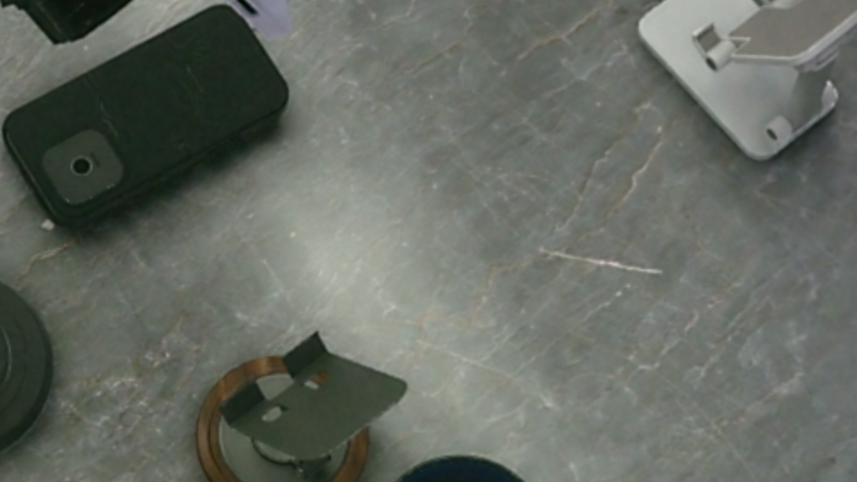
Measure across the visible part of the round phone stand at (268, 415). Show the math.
Real size ≈ 9.4 cm
Edge pixels: (215, 384), (364, 471)
Size in pixels = √((364 − 215)² + (471 − 384)²) = 173 px
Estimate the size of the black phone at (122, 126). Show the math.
Real size ≈ 15.2 cm
Edge pixels: (30, 176), (265, 49)
Size in pixels = √((265 − 30)² + (176 − 49)²) = 267 px
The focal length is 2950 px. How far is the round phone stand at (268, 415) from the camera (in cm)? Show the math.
Depth = focal length × real size ÷ size in pixels = 2950 × 9.4 ÷ 173 = 160.3 cm
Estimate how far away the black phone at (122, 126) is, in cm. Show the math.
Depth = focal length × real size ÷ size in pixels = 2950 × 15.2 ÷ 267 = 167.9 cm
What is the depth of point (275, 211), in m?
1.657
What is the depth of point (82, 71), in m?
1.681
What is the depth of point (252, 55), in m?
1.658
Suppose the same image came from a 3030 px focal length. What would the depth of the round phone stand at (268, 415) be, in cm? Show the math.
Depth = focal length × real size ÷ size in pixels = 3030 × 9.4 ÷ 173 = 164.6 cm
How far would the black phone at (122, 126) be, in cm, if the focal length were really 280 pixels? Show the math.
Depth = focal length × real size ÷ size in pixels = 280 × 15.2 ÷ 267 = 15.9 cm
